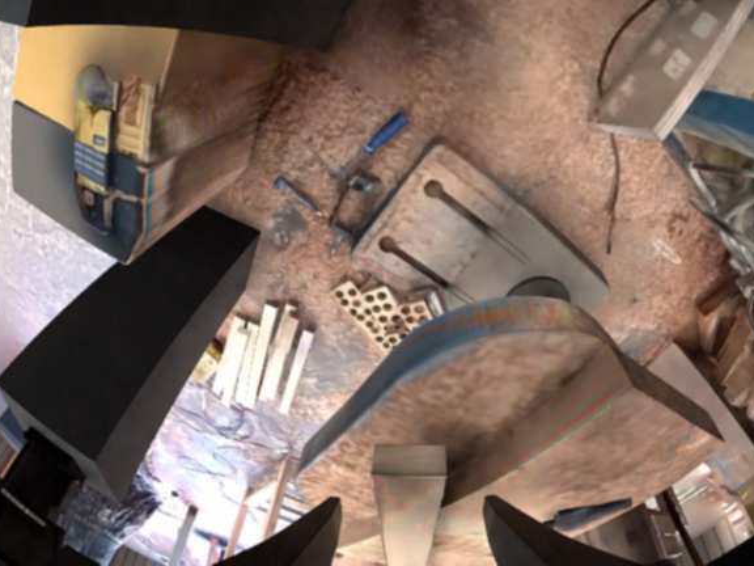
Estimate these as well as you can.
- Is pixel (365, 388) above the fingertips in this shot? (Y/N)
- Y.
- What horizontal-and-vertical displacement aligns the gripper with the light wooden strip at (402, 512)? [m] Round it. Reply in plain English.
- The move is 0.00 m left and 0.02 m down.
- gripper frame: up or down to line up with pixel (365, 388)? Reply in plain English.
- In the gripper's frame, the vertical direction toward pixel (365, 388) is up.
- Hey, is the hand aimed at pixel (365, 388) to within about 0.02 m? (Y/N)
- N
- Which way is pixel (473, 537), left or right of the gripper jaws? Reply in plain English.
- Right!
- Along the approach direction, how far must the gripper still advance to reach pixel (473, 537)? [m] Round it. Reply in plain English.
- Approximately 0.06 m.
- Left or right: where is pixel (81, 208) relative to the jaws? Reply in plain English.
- Looks like left.
